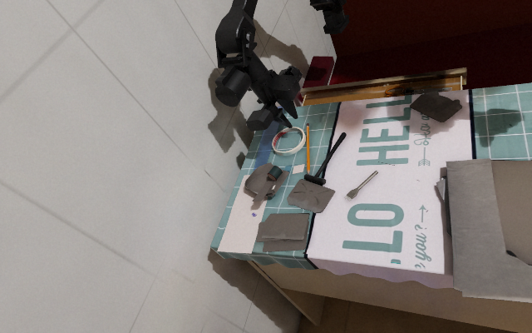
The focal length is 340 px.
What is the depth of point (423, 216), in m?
0.598
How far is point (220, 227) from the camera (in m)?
0.772
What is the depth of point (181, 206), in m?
0.747
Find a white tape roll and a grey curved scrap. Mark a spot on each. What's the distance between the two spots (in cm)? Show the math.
White tape roll: pixel (292, 129), depth ≈ 86.8 cm
Grey curved scrap: pixel (259, 176), depth ≈ 81.7 cm
Gap across the image ≈ 14.4 cm
Depth gap = 86.8 − 81.7 = 5.1 cm
Distance = √(gap across the image² + depth gap²) = √(14.4² + 5.1²) = 15.3 cm
